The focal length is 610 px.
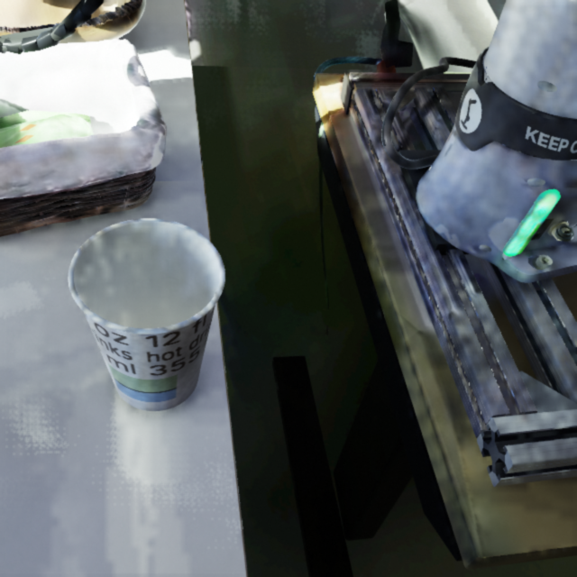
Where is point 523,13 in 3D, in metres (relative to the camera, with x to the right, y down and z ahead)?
(0.163, -0.191, 0.421)

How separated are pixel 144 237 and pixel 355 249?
1.056 ft

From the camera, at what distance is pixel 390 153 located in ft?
1.892

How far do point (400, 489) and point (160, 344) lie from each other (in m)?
0.699

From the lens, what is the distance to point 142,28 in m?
0.734

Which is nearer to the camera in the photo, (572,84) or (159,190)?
(572,84)

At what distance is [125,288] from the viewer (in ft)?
1.340

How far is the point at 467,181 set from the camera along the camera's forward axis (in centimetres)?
51.6

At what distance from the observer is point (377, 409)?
0.889m

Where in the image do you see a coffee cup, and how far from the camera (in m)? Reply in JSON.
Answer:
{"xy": [120, 274], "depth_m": 0.397}

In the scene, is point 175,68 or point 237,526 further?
point 175,68

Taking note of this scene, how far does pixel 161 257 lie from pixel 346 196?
333mm

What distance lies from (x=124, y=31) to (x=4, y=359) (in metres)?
0.390

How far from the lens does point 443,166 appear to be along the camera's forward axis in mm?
543

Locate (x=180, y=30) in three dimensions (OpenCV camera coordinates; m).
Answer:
(-0.132, -0.316, 0.742)

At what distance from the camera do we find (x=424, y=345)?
0.532 meters

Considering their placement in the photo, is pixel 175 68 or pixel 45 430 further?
pixel 175 68

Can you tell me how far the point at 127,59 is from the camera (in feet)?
1.741
